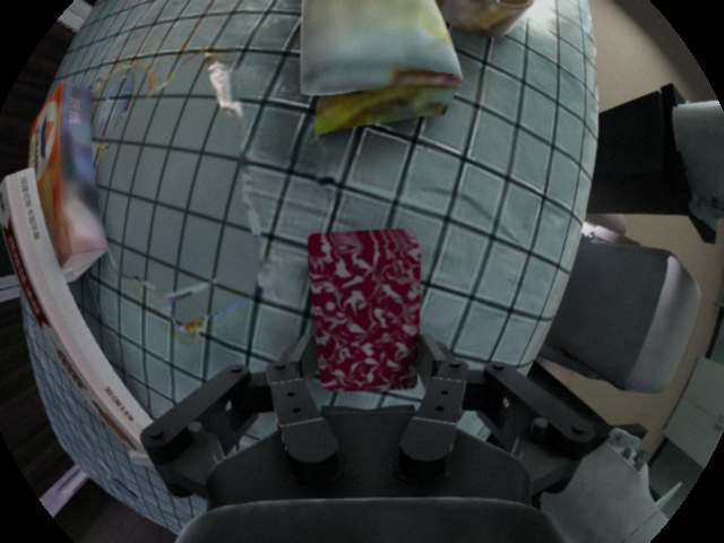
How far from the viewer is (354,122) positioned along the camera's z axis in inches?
6.20

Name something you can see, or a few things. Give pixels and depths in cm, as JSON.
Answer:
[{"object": "crimson patterned block", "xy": [378, 328], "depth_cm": 14.6}, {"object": "long white box", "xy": [82, 347], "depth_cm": 14.9}]

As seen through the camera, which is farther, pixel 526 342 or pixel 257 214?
pixel 526 342

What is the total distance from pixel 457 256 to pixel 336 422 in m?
0.15

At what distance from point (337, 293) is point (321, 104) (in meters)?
0.12

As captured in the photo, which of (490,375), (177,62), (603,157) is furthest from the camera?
(603,157)

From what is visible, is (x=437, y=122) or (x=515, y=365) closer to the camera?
(x=437, y=122)

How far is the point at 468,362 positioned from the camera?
20.3 cm

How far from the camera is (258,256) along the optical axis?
18.9cm

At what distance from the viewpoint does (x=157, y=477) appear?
24.0 cm

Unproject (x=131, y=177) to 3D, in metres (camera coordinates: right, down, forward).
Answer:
(-0.211, -0.086, 0.176)

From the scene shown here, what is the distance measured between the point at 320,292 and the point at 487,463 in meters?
0.11

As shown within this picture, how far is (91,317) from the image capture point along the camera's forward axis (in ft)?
0.65

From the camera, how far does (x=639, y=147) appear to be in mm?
211

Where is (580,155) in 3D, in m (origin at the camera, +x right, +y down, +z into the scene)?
(0.200, -0.106, 0.176)

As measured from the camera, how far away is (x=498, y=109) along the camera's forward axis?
170mm

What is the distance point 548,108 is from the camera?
168mm

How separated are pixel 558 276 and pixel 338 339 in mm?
197
